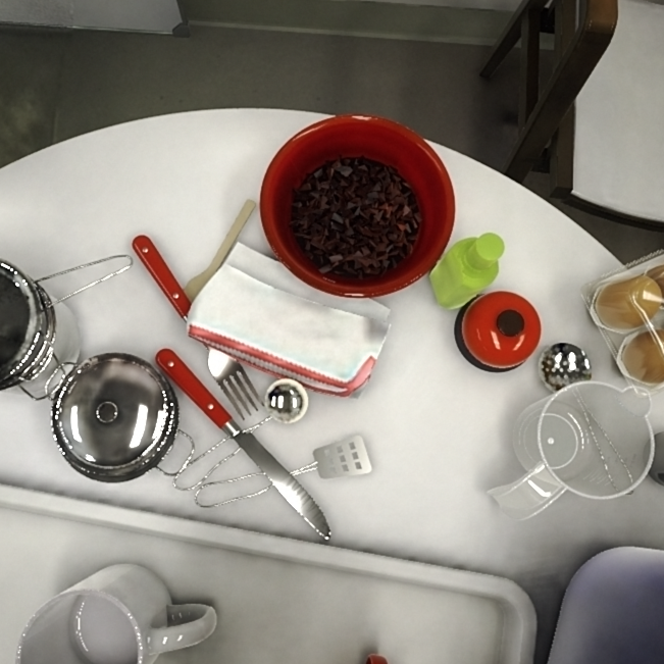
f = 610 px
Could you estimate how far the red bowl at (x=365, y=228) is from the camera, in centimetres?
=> Approximately 52.0 cm
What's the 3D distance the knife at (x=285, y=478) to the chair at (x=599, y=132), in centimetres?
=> Approximately 75.6 cm
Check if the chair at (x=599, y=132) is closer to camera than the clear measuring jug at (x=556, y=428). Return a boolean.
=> False
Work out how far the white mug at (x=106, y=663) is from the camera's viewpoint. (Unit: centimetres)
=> Approximately 46.5 cm
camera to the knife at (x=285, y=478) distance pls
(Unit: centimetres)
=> Approximately 50.5 cm
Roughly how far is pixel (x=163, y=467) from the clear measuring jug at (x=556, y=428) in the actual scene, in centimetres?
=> Approximately 33.6 cm
